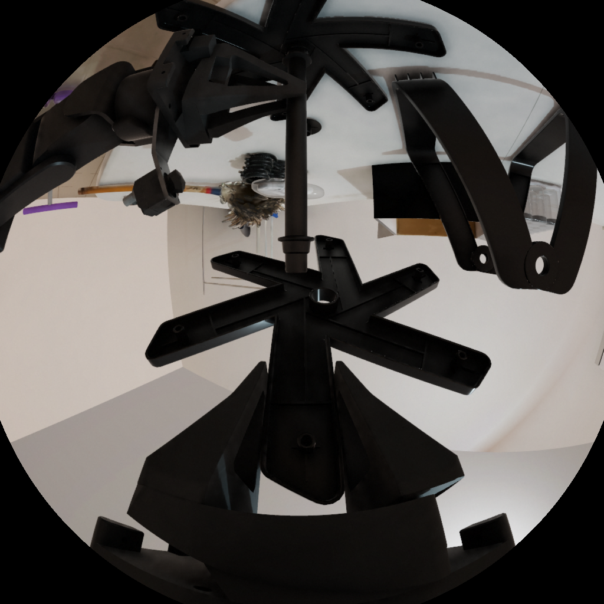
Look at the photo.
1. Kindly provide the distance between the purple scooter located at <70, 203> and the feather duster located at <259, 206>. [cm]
85 centimeters
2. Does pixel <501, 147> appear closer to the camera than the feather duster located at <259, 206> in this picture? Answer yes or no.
yes
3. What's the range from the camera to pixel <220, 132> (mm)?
137 millimeters
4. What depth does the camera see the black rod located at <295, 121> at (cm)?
12 centimeters
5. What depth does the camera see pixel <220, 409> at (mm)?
63 millimeters
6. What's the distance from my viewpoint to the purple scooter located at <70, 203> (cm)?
49 centimeters
